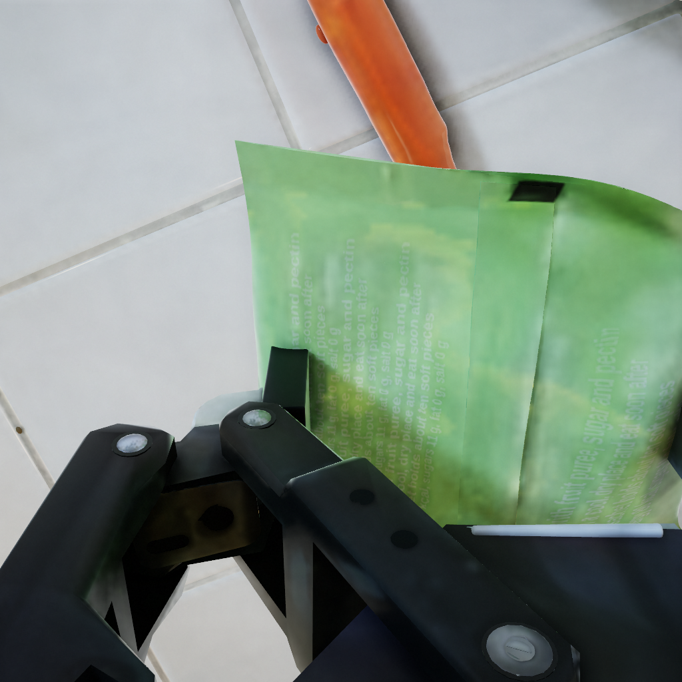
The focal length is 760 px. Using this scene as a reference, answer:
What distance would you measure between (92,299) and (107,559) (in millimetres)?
144

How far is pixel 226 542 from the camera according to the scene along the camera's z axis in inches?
4.65

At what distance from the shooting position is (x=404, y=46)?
0.640 feet

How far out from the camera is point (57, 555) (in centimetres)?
9.0

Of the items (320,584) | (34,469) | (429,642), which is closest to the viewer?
(429,642)

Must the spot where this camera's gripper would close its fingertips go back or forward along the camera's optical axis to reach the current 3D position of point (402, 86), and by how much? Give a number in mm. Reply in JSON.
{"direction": "forward", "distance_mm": 25}

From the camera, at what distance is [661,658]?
0.08 m

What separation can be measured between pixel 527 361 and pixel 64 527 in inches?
3.28

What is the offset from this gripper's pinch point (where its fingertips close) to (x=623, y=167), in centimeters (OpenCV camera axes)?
(5.2, -5.1, 4.7)

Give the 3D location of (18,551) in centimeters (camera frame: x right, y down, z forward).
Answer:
(-3.8, 2.5, 9.1)

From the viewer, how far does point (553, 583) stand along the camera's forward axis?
90 mm

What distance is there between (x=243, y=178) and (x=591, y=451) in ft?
0.27

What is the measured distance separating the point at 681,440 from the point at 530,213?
52mm

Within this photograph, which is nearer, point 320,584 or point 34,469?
point 320,584

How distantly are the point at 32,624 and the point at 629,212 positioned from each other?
113mm

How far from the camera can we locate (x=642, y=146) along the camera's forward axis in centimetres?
21.7

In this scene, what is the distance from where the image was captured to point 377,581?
0.08 meters

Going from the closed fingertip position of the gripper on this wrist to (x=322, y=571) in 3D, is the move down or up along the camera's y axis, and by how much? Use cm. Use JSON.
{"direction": "down", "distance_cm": 2.9}

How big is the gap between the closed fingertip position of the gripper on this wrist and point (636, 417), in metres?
0.04

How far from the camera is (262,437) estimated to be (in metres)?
0.11

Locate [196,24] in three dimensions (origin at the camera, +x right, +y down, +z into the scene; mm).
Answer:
(-39, -84, 203)

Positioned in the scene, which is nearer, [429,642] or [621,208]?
[429,642]

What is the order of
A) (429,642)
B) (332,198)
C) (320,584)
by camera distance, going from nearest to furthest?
1. (429,642)
2. (320,584)
3. (332,198)

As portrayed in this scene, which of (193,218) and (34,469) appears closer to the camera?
(193,218)

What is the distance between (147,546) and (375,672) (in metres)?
0.05

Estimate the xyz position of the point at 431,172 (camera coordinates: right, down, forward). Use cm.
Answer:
(1.6, -2.9, 13.2)

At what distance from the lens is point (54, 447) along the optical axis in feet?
0.78
